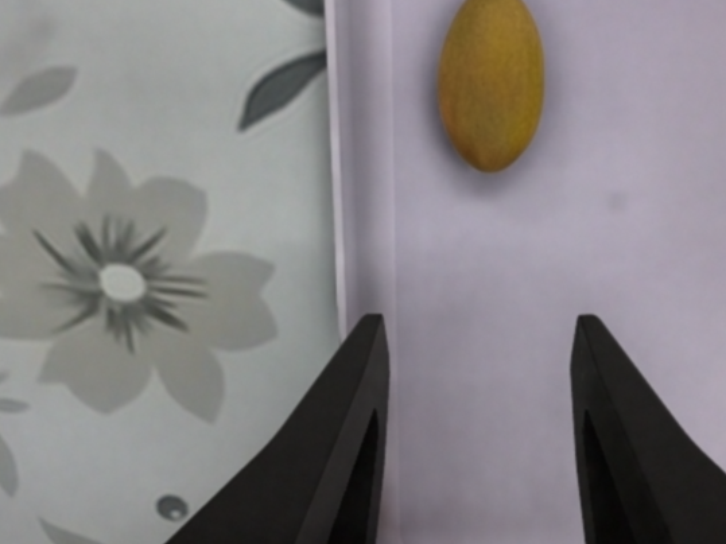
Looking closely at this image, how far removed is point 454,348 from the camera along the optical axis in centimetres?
16.4

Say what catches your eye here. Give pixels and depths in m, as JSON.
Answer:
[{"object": "olive", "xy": [492, 38], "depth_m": 0.123}]

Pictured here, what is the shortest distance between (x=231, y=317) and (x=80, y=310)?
3.9cm

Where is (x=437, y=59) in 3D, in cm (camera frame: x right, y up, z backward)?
(1.8, 4.8, -14.5)

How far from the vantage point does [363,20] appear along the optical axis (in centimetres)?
14.4

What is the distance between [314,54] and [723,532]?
0.131 m

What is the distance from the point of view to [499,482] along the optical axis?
0.172 m

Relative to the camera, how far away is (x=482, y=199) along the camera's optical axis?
15.2 cm

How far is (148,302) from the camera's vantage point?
179 mm

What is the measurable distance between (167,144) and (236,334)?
0.166 ft

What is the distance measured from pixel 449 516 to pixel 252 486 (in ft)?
0.404

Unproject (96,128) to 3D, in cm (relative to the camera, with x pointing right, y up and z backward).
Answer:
(-6.2, 3.5, -16.8)

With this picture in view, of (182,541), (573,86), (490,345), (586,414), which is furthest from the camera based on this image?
(490,345)

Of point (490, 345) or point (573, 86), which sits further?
point (490, 345)

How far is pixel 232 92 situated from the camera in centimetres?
15.9

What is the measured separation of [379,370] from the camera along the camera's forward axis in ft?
0.334

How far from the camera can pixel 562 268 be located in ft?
0.501

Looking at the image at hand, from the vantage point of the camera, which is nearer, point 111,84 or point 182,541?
point 182,541
